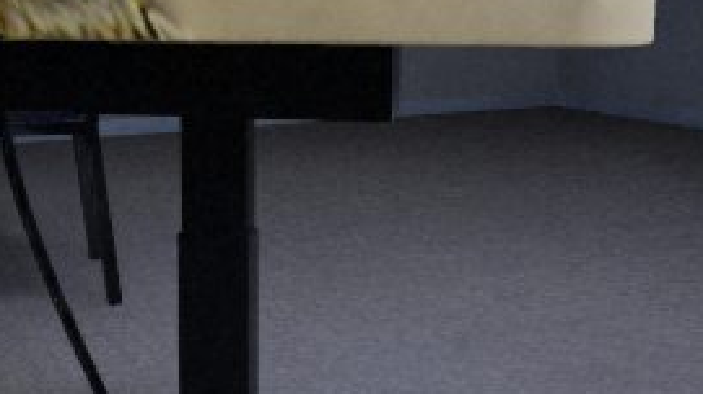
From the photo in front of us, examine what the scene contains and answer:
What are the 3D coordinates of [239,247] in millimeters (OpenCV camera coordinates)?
(-113, 51, 1131)

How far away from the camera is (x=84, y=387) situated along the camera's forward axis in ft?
6.583

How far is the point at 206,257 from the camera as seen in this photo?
1.138m

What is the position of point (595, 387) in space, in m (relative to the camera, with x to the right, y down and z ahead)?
(0.421, 0.331, 2.080)

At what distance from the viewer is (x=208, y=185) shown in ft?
3.692

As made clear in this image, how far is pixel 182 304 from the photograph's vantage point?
115.2cm

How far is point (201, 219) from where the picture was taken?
113.4 cm

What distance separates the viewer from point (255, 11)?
1.045 ft

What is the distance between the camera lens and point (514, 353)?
2245 millimetres

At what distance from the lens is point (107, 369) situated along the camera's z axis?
82.70 inches

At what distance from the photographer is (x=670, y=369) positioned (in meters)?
2.182
